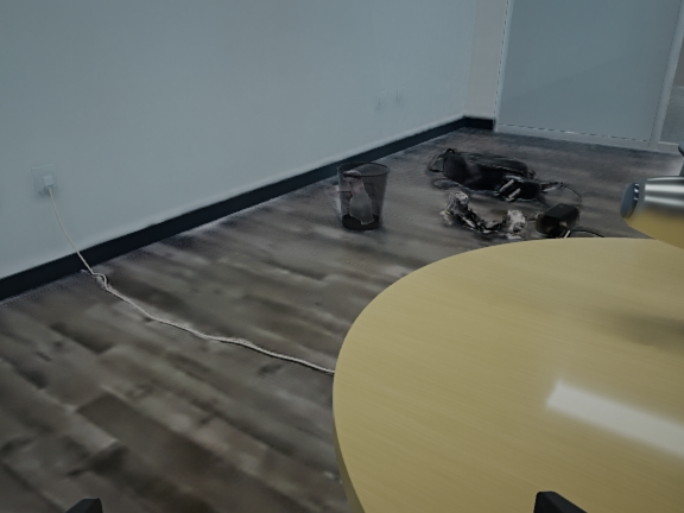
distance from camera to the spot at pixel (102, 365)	1.69 m
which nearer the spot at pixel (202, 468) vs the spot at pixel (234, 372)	the spot at pixel (202, 468)
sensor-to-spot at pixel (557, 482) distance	0.34 m
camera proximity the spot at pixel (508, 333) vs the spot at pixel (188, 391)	the spot at pixel (508, 333)
